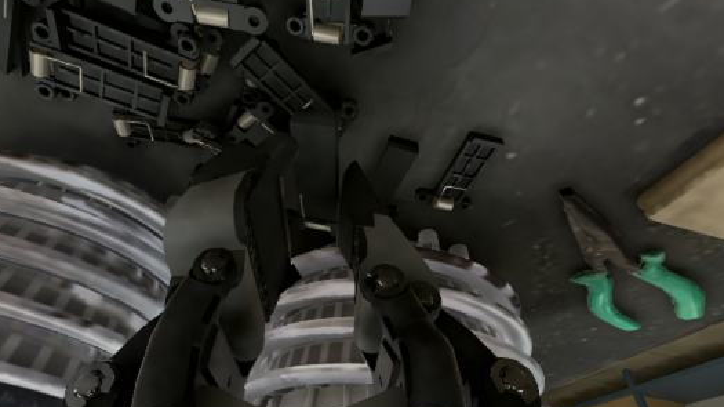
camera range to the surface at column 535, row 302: 28.7cm.
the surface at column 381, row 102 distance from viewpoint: 16.0cm.
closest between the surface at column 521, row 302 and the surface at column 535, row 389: The surface at column 535, row 389.
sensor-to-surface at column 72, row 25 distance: 11.2cm.
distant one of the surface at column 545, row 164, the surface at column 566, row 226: The surface at column 566, row 226.
